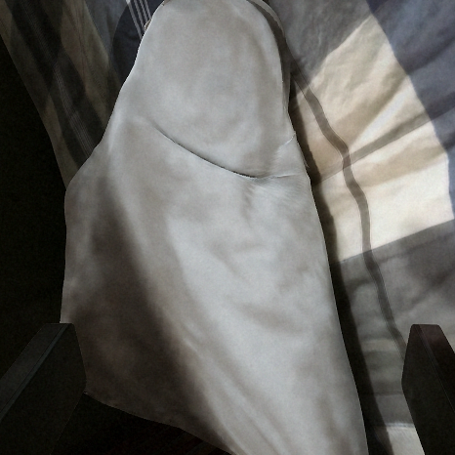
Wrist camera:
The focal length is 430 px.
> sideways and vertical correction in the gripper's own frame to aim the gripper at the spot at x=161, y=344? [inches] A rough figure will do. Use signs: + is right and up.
(-4, -8)
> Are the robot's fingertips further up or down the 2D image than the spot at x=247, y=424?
up
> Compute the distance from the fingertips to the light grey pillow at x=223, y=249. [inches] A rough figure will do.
9
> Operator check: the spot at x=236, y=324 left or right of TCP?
left
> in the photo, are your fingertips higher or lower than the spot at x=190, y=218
lower
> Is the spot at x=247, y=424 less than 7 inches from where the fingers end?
no
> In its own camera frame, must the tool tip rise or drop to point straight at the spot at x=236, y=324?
down
